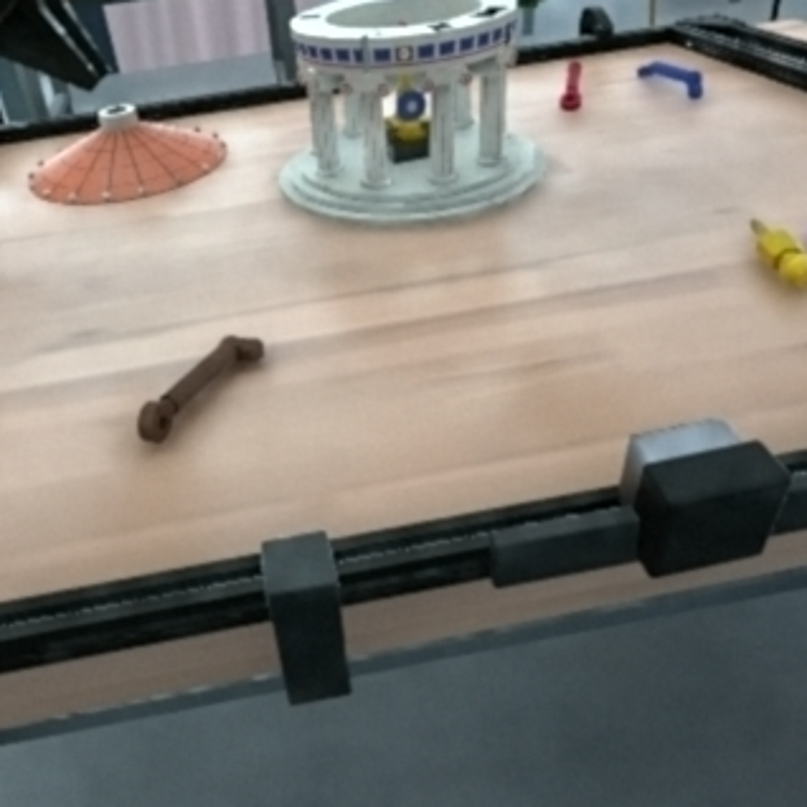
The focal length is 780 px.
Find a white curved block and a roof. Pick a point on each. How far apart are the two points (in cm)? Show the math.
White curved block: pixel (419, 41), depth ≈ 56.1 cm
Roof: pixel (173, 163), depth ≈ 75.8 cm
Offset across the image ≈ 21.4 cm
Depth offset = 75.8 - 56.1 = 19.7 cm
Total distance = √(offset across the image² + depth offset²) = √(21.4² + 19.7²) = 29.1 cm
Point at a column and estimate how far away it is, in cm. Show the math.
Position in the image: (437, 120)
Edge pixels: (442, 83), (442, 184)
Apparent size = 184 - 83 = 101 px
Real size ≈ 7.7 cm
Depth = focal length × real size / apparent size = 780 × 7.7 / 101 = 59.5 cm
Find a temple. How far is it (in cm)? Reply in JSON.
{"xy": [336, 189], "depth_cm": 64.3}
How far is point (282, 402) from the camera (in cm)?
43.7
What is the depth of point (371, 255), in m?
0.58
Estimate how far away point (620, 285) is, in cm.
50.3
